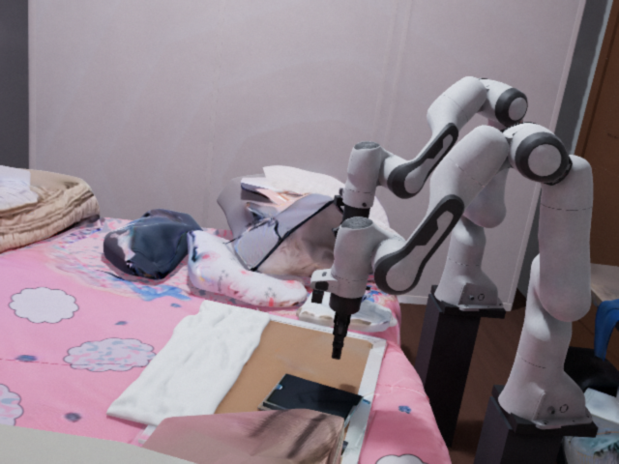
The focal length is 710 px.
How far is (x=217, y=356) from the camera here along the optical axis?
180.5 centimetres

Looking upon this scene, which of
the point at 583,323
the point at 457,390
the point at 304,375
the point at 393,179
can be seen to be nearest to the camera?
the point at 304,375

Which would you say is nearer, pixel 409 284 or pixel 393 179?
pixel 409 284

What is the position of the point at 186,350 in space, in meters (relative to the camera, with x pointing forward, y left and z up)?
(1.813, 0.315, -0.303)

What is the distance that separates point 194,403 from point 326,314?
57.9cm

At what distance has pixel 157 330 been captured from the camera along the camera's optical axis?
1.922m

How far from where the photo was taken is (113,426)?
1525 mm

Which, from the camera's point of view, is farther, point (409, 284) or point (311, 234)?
point (311, 234)

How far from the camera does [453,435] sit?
244.9 centimetres

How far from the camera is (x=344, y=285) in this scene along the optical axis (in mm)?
1626

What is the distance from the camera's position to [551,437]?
1.710 meters

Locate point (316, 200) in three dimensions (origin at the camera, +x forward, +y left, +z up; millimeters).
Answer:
(2225, -23, 99)

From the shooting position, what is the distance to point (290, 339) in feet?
6.461

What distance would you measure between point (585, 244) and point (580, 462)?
86.6cm

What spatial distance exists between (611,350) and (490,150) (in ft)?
5.856

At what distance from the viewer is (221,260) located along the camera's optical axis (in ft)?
7.241

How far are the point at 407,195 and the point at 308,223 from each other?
15.47 inches
